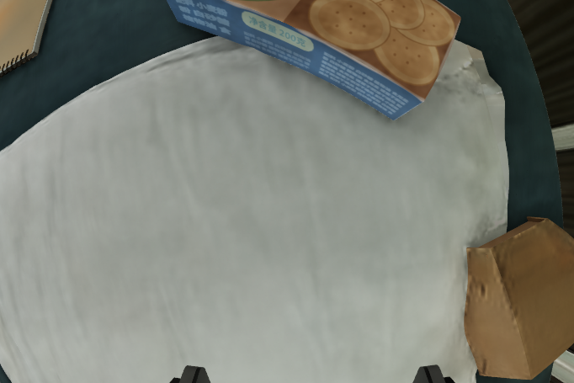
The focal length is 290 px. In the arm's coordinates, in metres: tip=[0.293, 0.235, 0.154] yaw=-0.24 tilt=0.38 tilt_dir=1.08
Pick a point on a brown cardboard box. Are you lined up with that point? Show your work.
Brown cardboard box: at (525, 289)
Where the gripper would land: (296, 296)
Gap right in the picture ~ 0.183 m
Gap up in the picture ~ 0.004 m
Picture right, in the arm's axes = (cos(yaw), sin(yaw)) = (cos(-0.24), sin(-0.24)) = (0.971, -0.238)
Picture up, in the arm's axes = (-sin(yaw), cos(yaw)) = (0.238, 0.971)
Move = gap right * picture right + gap up * picture up = 0.183 * (0.971, -0.238) + 0.004 * (0.238, 0.971) = (0.179, -0.040) m
Target = tip + move = (0.293, 0.235) + (0.179, -0.040) = (0.472, 0.195) m
Distance to move = sqrt(0.179**2 + (-0.040)**2) = 0.183 m
Lined up (within 0.02 m)? 0.183 >= 0.02, so no
